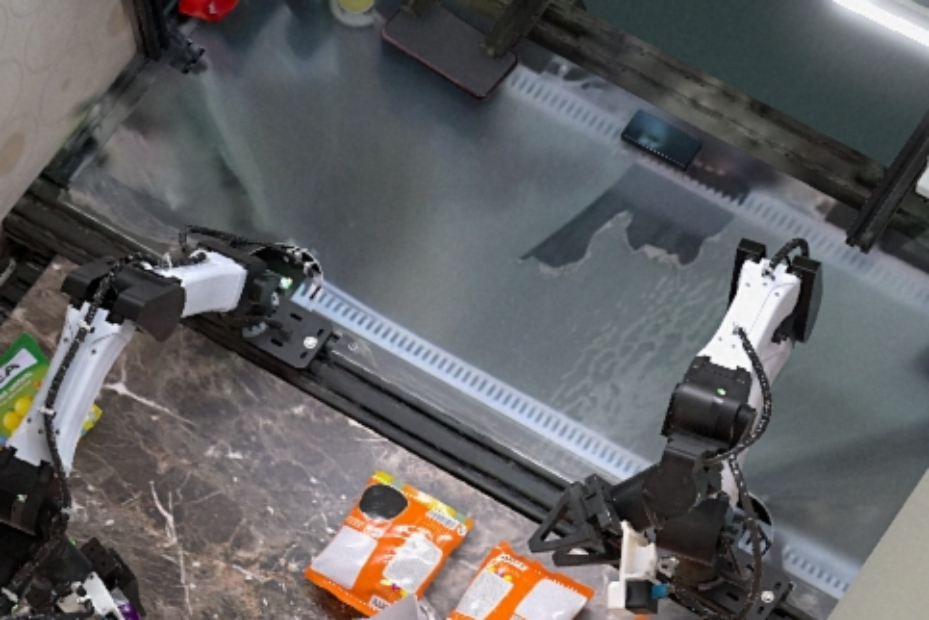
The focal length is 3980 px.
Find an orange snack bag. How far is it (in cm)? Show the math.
Position in the image: (387, 522)
Endpoints: (350, 604), (425, 494)
Span in pixels = √((425 − 350)² + (604 − 494)²) = 133 px
Real span ≈ 15.7 cm
Depth = focal length × real span ÷ span in pixels = 3980 × 15.7 ÷ 133 = 469.8 cm
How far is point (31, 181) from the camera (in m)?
4.660
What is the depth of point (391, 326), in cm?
456.6
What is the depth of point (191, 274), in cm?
428.7
